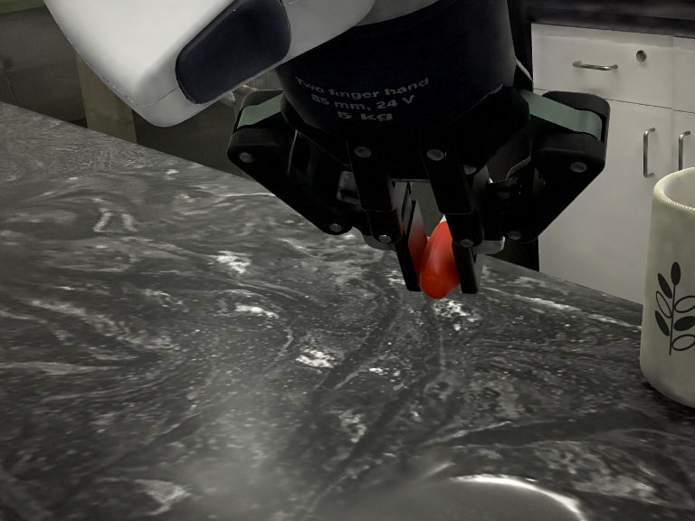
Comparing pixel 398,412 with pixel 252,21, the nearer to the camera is pixel 252,21.
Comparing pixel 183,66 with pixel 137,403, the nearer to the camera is pixel 183,66.
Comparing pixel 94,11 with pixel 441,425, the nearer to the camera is pixel 94,11.
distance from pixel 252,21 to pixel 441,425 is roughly 33.9 cm
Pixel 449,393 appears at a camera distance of 60.2 cm.
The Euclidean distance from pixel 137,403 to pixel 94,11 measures 37.6 cm.
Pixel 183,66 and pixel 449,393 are 36.8 cm apart.
